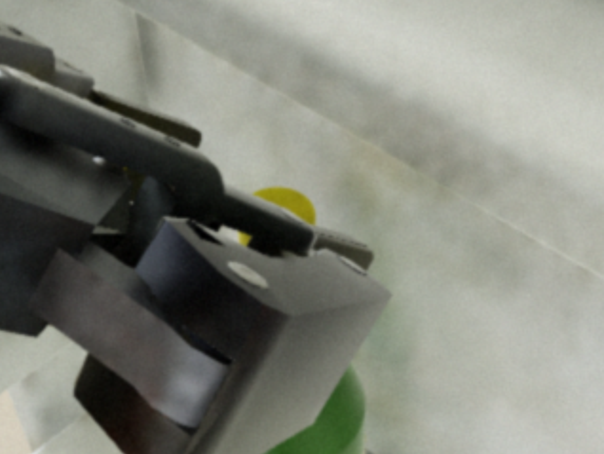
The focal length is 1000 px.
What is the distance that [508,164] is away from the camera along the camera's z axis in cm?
14.8

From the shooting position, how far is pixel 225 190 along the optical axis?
16.5cm

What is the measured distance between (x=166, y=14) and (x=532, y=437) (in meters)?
0.143

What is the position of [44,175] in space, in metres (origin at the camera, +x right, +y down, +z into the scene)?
(-0.035, -0.007, 0.132)

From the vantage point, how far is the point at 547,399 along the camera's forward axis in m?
0.245

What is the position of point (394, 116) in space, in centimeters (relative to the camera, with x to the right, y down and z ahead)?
(1.4, -1.7, 16.0)

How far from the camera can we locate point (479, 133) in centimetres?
14.9

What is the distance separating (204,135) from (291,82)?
0.122 meters

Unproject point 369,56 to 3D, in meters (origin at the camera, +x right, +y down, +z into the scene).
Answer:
(0.011, -0.027, 0.159)

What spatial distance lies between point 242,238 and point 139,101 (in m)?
0.090

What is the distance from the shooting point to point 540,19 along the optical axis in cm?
16.2

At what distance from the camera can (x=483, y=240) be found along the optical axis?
0.229 meters

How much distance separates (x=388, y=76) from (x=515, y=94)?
0.065 ft

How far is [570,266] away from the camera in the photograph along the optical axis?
0.214 m

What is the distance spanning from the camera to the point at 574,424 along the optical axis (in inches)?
9.56

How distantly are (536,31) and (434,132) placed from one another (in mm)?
24

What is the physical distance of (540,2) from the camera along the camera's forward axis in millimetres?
166
